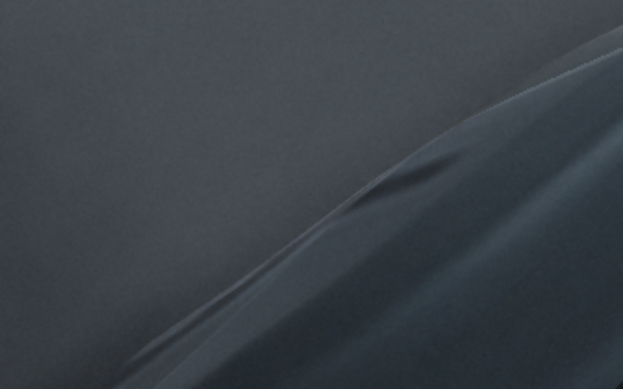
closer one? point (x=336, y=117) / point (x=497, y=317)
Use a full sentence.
Depth-wise, of point (x=336, y=117) and point (x=497, y=317), the nearer is point (x=497, y=317).
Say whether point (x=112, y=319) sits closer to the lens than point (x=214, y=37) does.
yes
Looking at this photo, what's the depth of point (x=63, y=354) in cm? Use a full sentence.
Measured from the camera, point (x=63, y=354) is 14.9 cm away.
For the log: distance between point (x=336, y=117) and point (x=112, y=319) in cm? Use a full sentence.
The vector from point (x=336, y=117) to point (x=112, y=319) has a length of 4.2 cm.
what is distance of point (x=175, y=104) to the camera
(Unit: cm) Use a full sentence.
In this image, the depth of point (x=175, y=104) is roughly 17.1 cm.
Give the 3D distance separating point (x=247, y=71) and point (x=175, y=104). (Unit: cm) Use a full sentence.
Measured in 3D, the distance from point (x=247, y=71) to point (x=175, y=104) is 1.2 cm.
